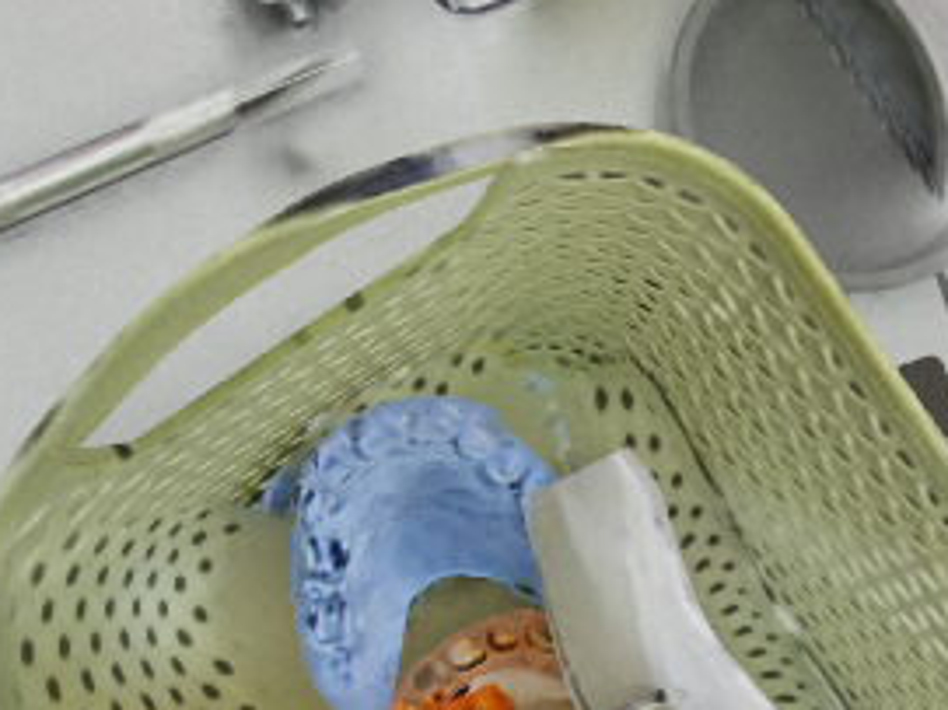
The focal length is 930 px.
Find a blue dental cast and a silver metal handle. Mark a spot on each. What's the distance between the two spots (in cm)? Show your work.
Blue dental cast: pixel (411, 456), depth ≈ 17.3 cm
Silver metal handle: pixel (176, 138), depth ≈ 19.0 cm
Difference across the image ≈ 8.3 cm
Depth difference = 19.0 − 17.3 = 1.7 cm
Straight-line distance = √(difference across the image² + depth difference²) = √(8.3² + 1.7²) = 8.5 cm
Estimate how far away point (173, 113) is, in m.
0.19
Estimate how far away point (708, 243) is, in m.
0.13
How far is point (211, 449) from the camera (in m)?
0.14
